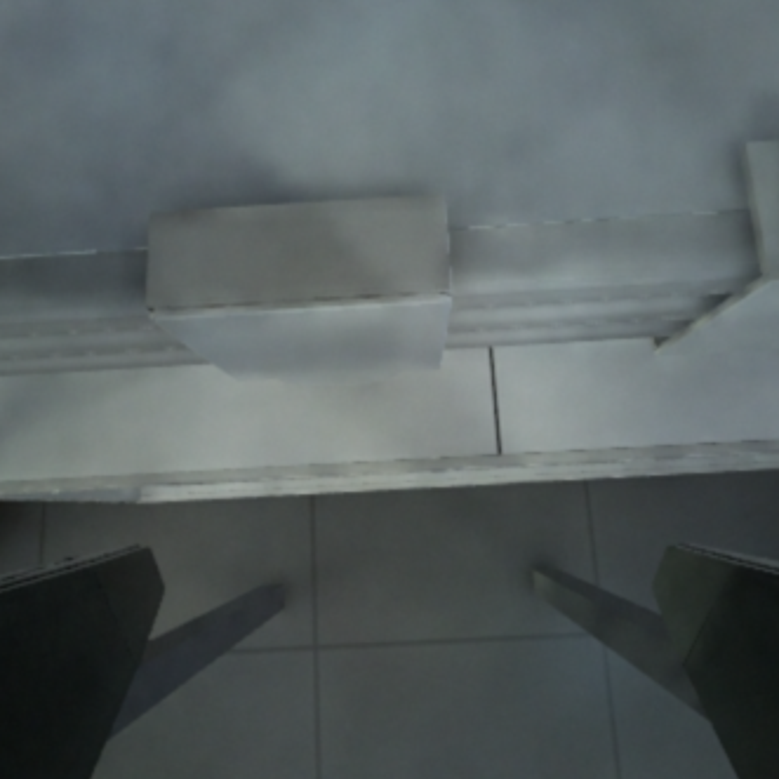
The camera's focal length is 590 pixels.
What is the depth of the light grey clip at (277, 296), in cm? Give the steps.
Real size: about 6.0 cm
Edges: (146, 305), (451, 285)
Size in the image = sqrt((451 - 146)^2 + (305 - 285)^2) = 306 px
Distance from the camera = focal length * real size / size in the image = 590 * 6.0 / 306 = 11.6 cm
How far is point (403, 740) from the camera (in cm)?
128.2
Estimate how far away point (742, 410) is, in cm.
70.7
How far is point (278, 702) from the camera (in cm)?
130.5
